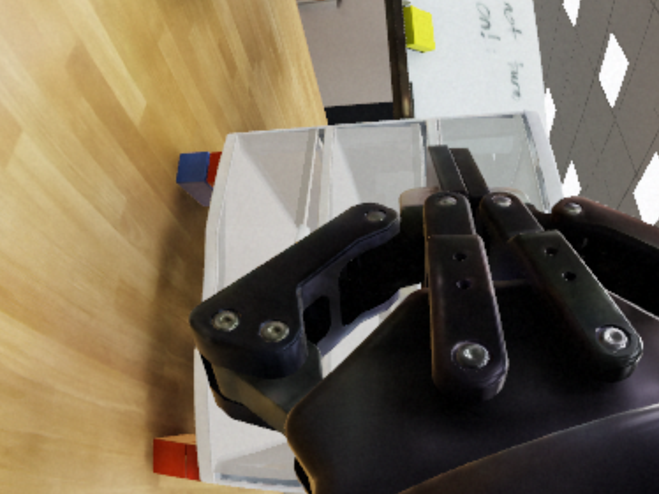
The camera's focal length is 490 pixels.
Not the pixel distance, the real one: how far is the surface at (x=16, y=431) from the surface at (x=115, y=332)? Tell me briefly.
11.2 centimetres or so.
Determine the additional camera distance of the surface at (x=27, y=210) over the surface at (x=377, y=408). Tell me briefly.
by 15.4 centimetres
Guess how far the surface at (x=16, y=431) is from the lens. Tell me briefly.
The camera is 21.1 centimetres from the surface at (x=16, y=431).
Tell me how far it is between the surface at (x=626, y=251) and the surface at (x=164, y=447). Tell me briefly.
34.7 centimetres
